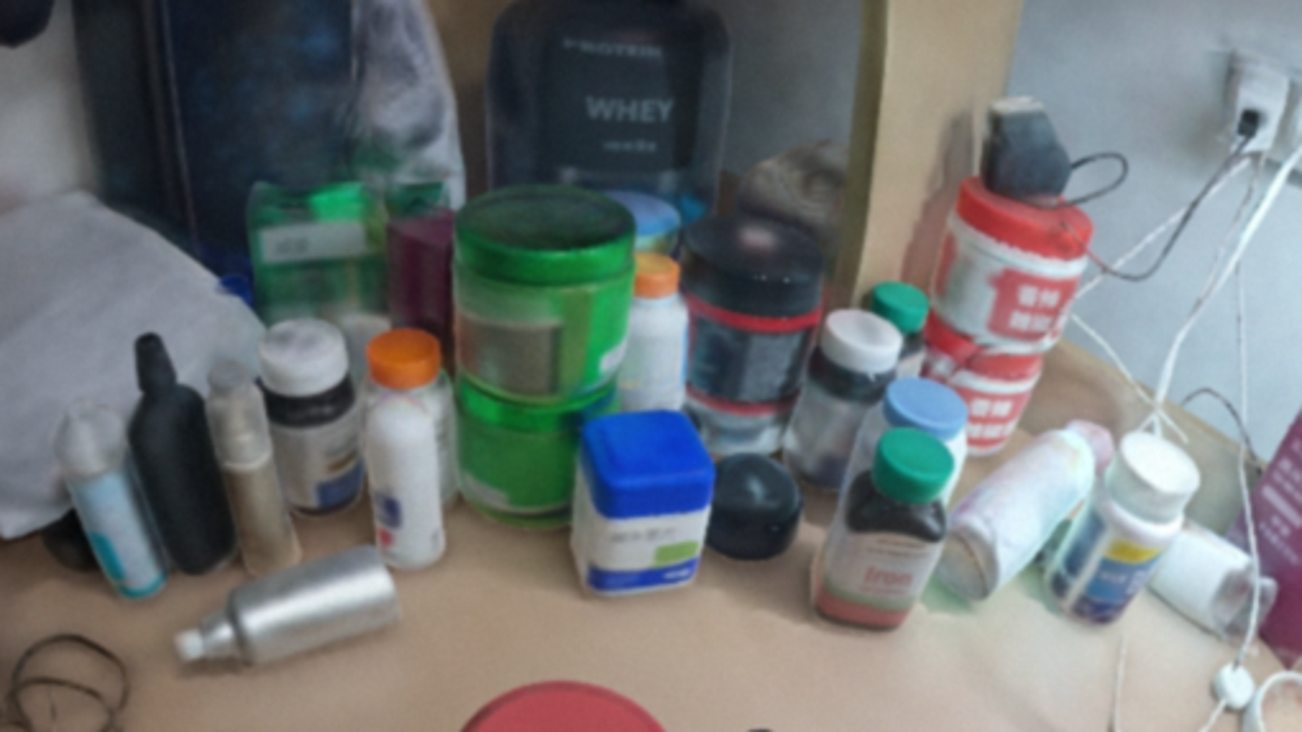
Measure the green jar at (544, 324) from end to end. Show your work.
Real size ~ 12.7 cm
Edges: (544, 184), (544, 409)
Apparent size = 409 - 184 = 225 px
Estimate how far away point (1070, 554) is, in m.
0.437
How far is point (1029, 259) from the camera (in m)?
0.467
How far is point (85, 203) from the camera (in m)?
0.574
